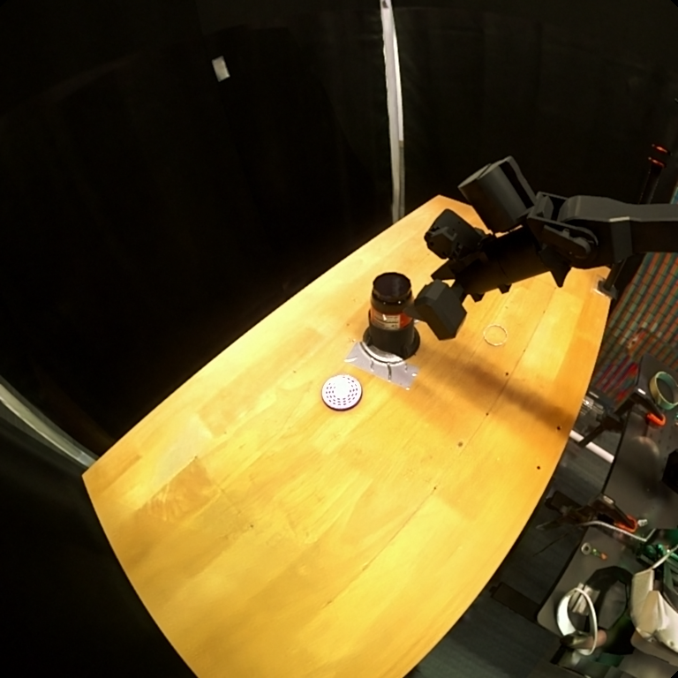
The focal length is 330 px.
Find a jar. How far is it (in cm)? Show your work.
Pixel: (382, 303)
Edges: (391, 271), (391, 329)
Span in the image = 329 - 271 = 58 px
Physical span ~ 9.2 cm
Distance from the camera = focal length * physical span / span in the image = 330 * 9.2 / 58 = 52.3 cm
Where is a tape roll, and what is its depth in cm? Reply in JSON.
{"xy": [653, 386], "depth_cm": 43.5}
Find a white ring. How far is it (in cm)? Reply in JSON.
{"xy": [561, 619], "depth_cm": 25.2}
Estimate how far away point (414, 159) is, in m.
0.978
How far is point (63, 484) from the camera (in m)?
0.443
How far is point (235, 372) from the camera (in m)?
0.577
